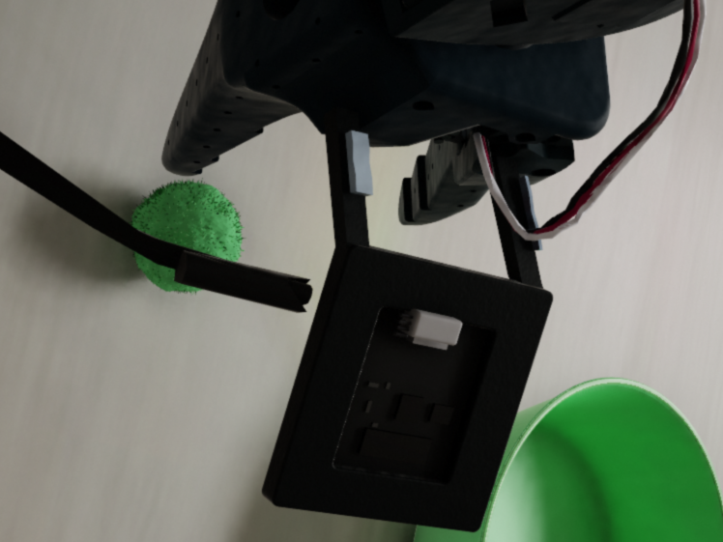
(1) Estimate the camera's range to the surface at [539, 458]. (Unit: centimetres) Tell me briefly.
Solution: The camera is 51.9cm from the surface at [539, 458].
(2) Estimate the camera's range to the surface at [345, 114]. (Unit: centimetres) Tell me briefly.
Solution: The camera is 30.4cm from the surface at [345, 114].
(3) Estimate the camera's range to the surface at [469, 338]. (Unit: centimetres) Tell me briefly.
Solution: The camera is 31.5cm from the surface at [469, 338].
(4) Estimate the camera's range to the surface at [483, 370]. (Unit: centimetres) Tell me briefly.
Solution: The camera is 31.6cm from the surface at [483, 370].
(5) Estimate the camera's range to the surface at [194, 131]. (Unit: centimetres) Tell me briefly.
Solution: The camera is 34.8cm from the surface at [194, 131].
